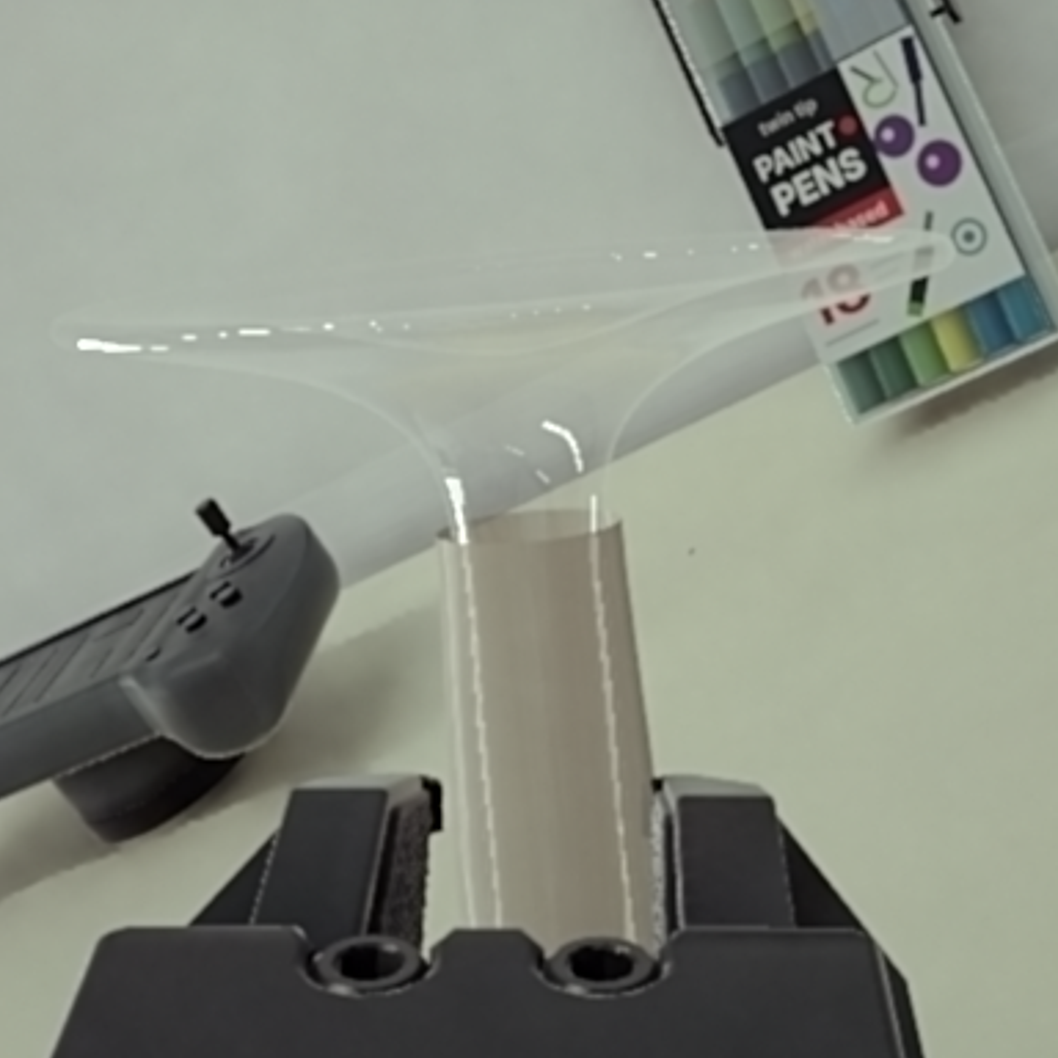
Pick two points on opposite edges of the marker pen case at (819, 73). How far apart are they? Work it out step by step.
Actual span ~ 8.3 cm
Edges: (705, 125), (961, 9)
Apparent span = sqrt((961 - 705)**2 + (125 - 9)**2) = 281 px
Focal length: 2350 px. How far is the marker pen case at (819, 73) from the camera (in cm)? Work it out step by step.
Distance from the camera = focal length * actual span / apparent span = 2350 * 8.3 / 281 = 69.4 cm
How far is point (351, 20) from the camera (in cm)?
76.0
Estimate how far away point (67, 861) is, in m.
0.77
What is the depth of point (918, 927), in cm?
46.4
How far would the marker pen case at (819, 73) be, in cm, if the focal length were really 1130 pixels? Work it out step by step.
Distance from the camera = focal length * actual span / apparent span = 1130 * 8.3 / 281 = 33.4 cm
